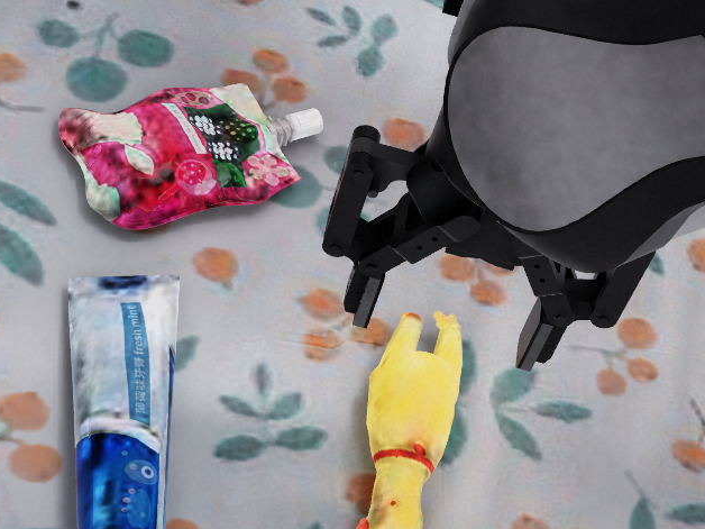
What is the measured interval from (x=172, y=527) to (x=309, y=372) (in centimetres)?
11.9

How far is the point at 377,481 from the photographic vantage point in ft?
2.931

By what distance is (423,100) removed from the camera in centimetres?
108.9

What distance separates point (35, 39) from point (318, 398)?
282mm

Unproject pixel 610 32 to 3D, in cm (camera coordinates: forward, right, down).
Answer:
(52.5, 7.4, -6.6)

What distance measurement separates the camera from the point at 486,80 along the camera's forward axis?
21.90 inches

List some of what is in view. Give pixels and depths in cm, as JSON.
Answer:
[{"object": "red pouch", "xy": [134, 148], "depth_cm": 98.6}, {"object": "yellow rubber chicken toy", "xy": [422, 432], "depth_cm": 89.6}]

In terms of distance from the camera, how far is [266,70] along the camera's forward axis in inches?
42.48

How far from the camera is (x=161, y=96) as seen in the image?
103.0 cm

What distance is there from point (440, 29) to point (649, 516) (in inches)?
13.73

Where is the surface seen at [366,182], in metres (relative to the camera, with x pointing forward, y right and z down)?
(0.777, 0.006, -0.035)

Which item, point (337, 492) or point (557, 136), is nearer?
point (557, 136)

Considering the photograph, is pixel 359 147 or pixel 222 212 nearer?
pixel 359 147

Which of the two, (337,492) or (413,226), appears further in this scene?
(337,492)

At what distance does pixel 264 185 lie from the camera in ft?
3.316

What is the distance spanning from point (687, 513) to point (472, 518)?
11.5 cm

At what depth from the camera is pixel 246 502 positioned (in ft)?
2.928

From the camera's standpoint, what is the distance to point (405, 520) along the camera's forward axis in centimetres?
87.4
